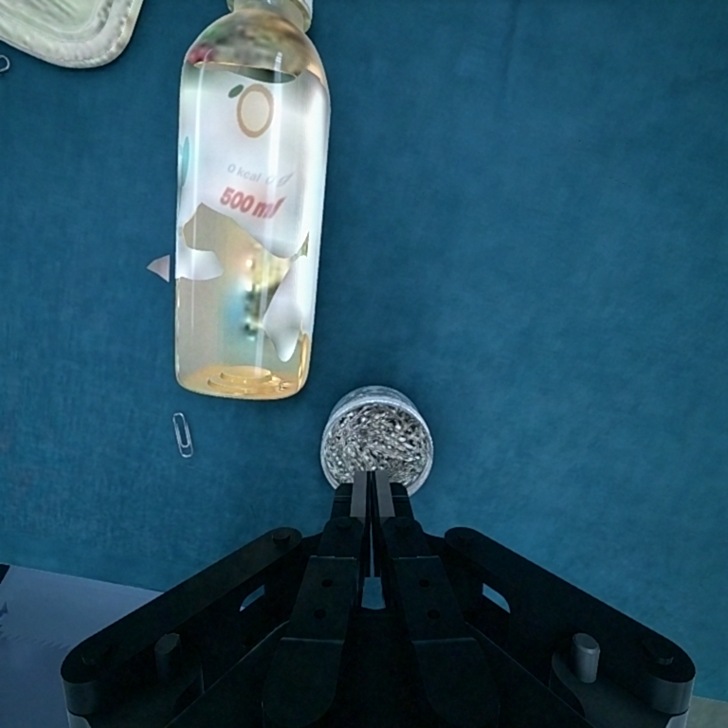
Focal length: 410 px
To point right at the drink bottle at (x=239, y=121), I need to shift 5 cm to the left and 15 cm up.
To line the gripper up with the clear paper clip tub at (x=364, y=396) in its own frame, it must move 3 cm up.
The forward offset of the clear paper clip tub at (x=364, y=396) from the gripper's fingertips along the gripper's pointing direction is 6 cm.
Looking down the gripper's axis, the fingertips are behind the drink bottle at (x=239, y=121) by 2 cm.
Pixel (x=396, y=380) lies roughly 9 cm from the fingertips.
Right now, pixel (x=230, y=425) is 12 cm from the gripper tips.
Pixel (x=308, y=114) is positioned to the gripper's left.
